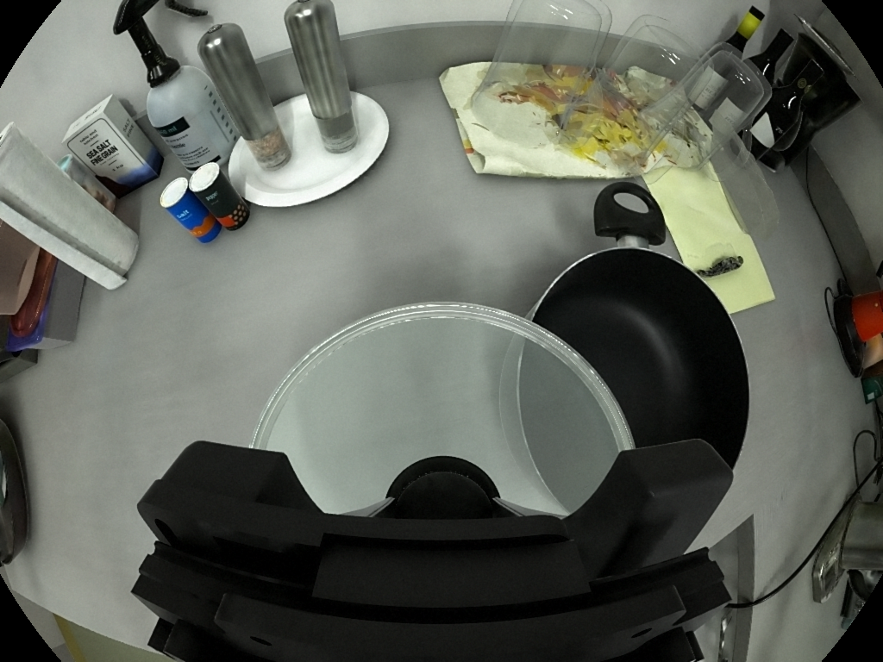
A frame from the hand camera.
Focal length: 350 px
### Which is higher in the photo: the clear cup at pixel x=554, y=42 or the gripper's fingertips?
the clear cup at pixel x=554, y=42

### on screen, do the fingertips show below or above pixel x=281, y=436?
below

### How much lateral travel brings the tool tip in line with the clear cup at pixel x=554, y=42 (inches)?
4.6 inches to the right

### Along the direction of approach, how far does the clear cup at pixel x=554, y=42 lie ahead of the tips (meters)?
about 0.239 meters

